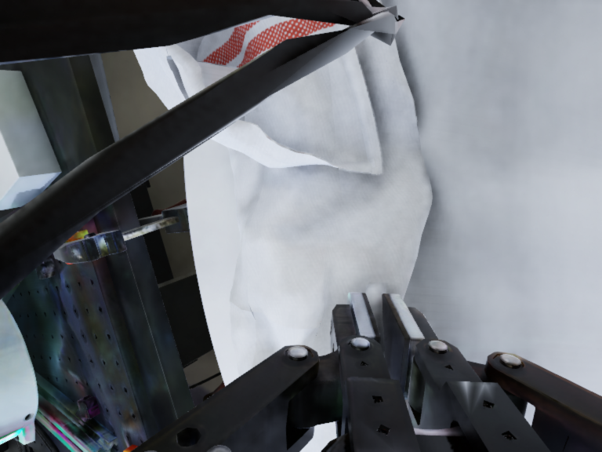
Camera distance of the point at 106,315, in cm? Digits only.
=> 37.0
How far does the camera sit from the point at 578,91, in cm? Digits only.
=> 17.2
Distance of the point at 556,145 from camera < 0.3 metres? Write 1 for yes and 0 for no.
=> 1
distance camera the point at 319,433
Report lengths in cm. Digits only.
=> 18.1
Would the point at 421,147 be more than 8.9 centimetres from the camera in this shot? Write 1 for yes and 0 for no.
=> 1
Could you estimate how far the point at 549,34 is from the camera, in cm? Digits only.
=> 17.3
